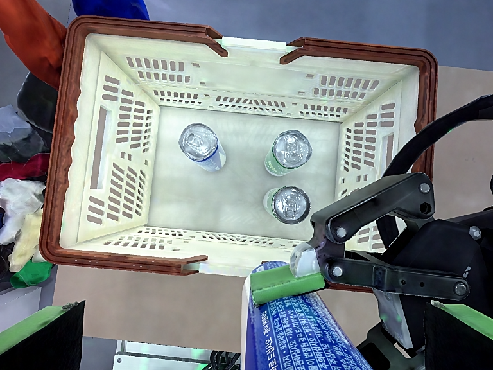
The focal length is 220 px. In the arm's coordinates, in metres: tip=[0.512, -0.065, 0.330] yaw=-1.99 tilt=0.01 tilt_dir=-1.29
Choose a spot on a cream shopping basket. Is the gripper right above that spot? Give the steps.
Cream shopping basket: at (414, 78)
Where the gripper would land: (246, 214)
Gap right in the picture: about 0.185 m
Gap up in the picture: about 0.168 m
Picture right, in the arm's axes = (cos(yaw), sin(yaw)) = (cos(-1.99), sin(-1.99)) = (-0.407, -0.913)
Picture up, in the arm's axes = (-sin(yaw), cos(yaw)) = (0.913, -0.407)
Move = gap right * picture right + gap up * picture up = 0.185 * (-0.407, -0.913) + 0.168 * (0.913, -0.407) = (0.078, -0.237) m
Target = tip + move = (0.512, -0.065) + (0.078, -0.237) = (0.590, -0.302) m
Length of the move = sqrt(0.078^2 + (-0.237)^2) = 0.250 m
Lined up (within 0.02 m)? 0.250 >= 0.02, so no
